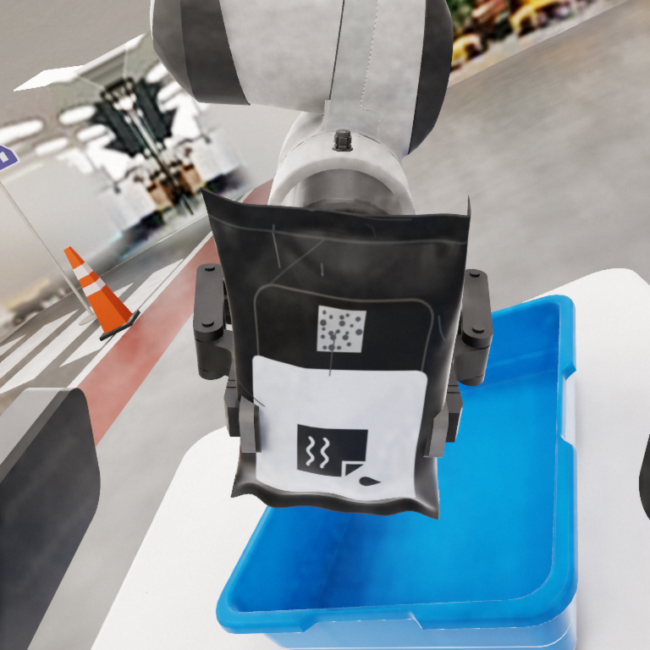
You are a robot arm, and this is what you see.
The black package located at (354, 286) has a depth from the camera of 0.177 m.
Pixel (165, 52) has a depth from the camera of 0.360 m.
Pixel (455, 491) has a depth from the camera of 0.500 m.
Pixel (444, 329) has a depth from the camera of 0.183 m.
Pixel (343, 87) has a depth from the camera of 0.363 m.
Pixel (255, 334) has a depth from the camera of 0.191 m.
